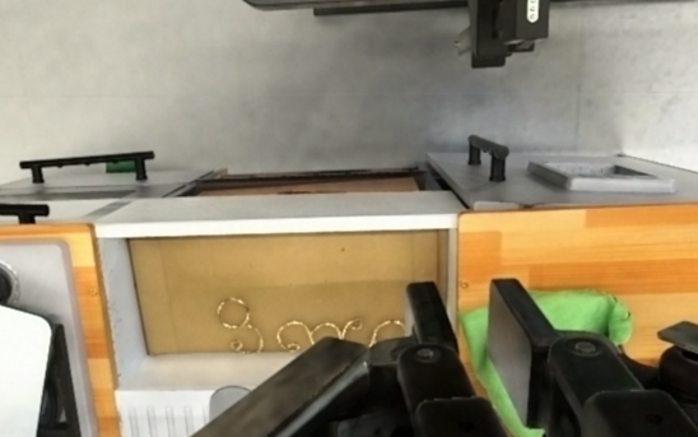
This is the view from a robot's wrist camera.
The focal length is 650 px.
Operator: Is it more than 1000mm from the camera to the point at x=484, y=238? Yes or no?
Robot: No
Operator: Need depth of the grey door located at x=598, y=184 from the camera. (in mm)
Robot: 661
Operator: How far back from the lens is the point at x=189, y=49? (in mm)
Robot: 1106
